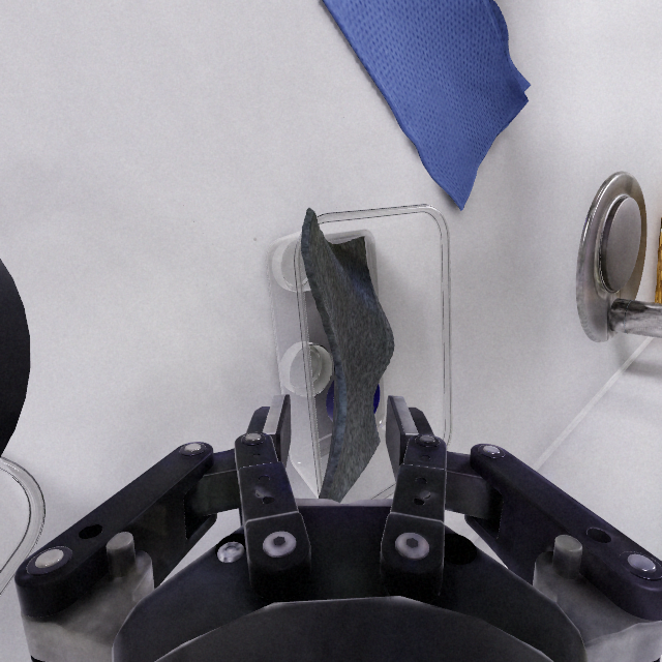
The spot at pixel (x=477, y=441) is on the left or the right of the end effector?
right
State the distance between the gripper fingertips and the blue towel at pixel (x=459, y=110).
26cm
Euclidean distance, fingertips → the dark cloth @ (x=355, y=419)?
7cm
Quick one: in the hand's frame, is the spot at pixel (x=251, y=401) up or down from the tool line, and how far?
2cm down
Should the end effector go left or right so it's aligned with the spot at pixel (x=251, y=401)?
left
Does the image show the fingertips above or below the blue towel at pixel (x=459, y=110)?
below
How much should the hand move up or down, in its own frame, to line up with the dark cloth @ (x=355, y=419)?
3cm down
